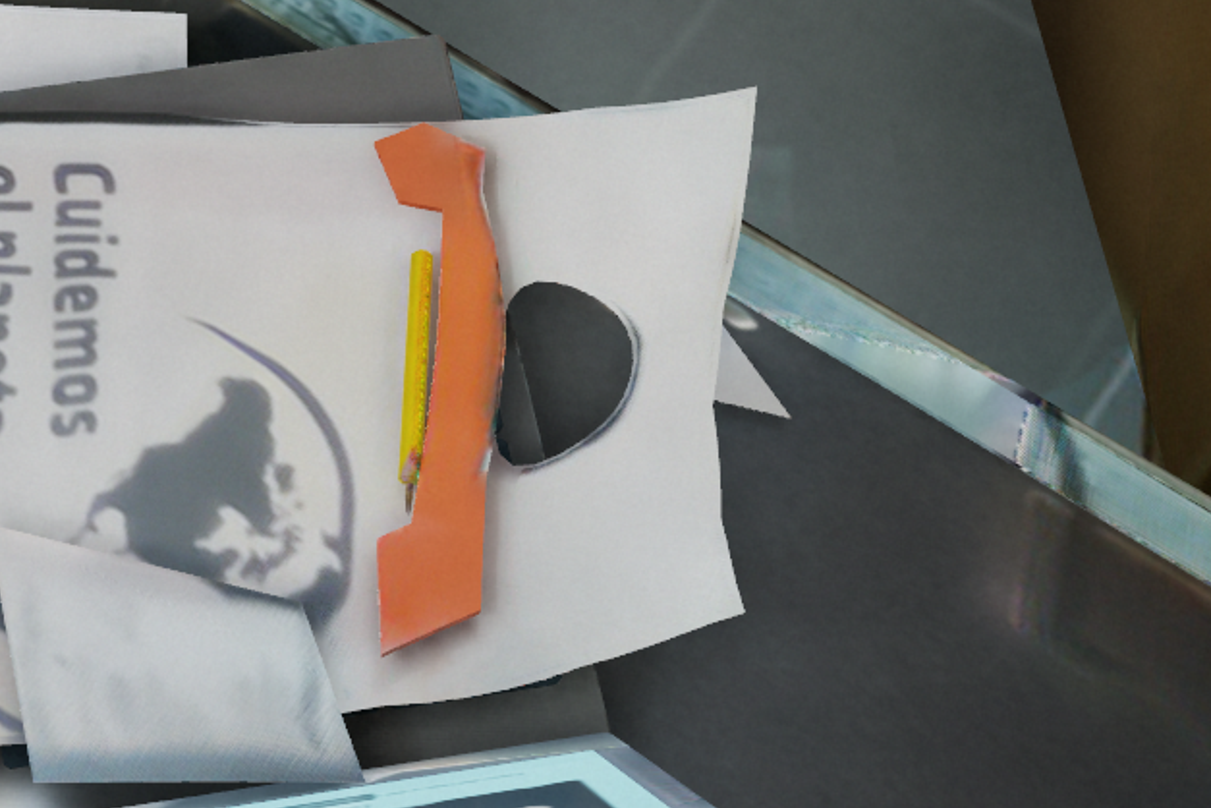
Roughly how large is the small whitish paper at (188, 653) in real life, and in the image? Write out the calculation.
Actual size ≈ 7.5 cm
Endpoints: (10, 653), (318, 653)
Size in the image = 318 − 10 = 308 px
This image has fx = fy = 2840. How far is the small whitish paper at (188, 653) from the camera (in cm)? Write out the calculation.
Distance from the camera = focal length × actual size / size in the image = 2840 × 7.5 / 308 = 69.2 cm
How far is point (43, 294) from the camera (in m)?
0.734
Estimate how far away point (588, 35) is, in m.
2.081
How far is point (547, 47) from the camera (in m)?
2.075
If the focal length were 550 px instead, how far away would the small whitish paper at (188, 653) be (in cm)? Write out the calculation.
Distance from the camera = focal length × actual size / size in the image = 550 × 7.5 / 308 = 13.4 cm
